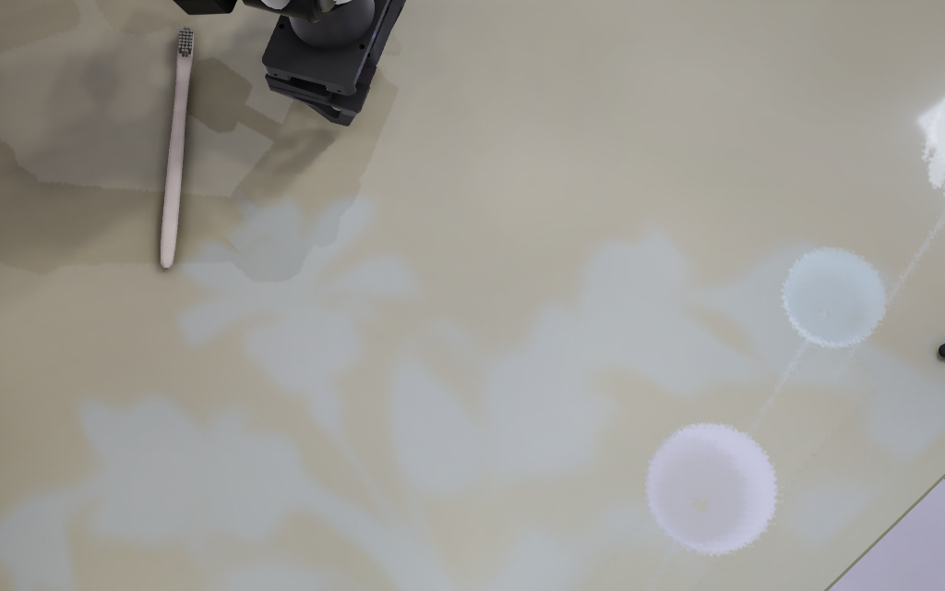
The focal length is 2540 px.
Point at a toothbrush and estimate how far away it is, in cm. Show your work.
Pixel: (179, 114)
Endpoints: (165, 268), (187, 26)
Span in pixels = sqrt((187 - 165)^2 + (268 - 26)^2) = 243 px
Actual span ≈ 17.7 cm
Depth = focal length * actual span / span in pixels = 2540 * 17.7 / 243 = 185.0 cm
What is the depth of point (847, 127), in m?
1.799
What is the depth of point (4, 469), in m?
1.664
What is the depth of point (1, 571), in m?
1.641
